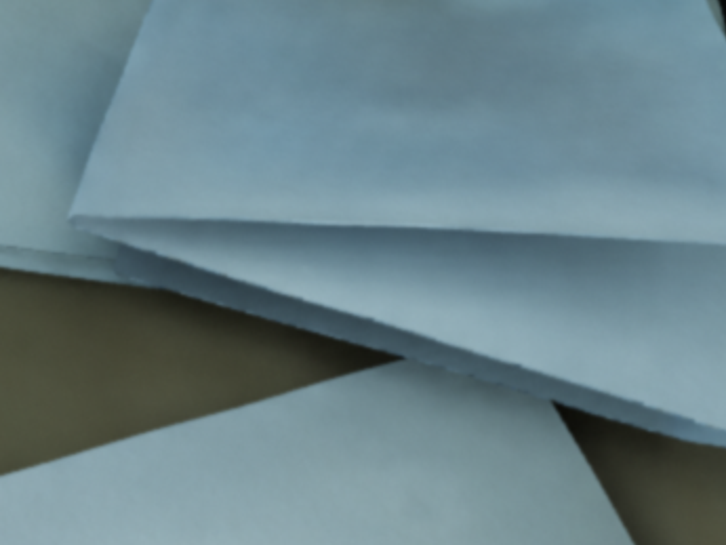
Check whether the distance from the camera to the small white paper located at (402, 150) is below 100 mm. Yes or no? No.
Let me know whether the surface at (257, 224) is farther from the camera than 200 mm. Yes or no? Yes.
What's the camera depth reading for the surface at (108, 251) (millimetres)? 254 mm.
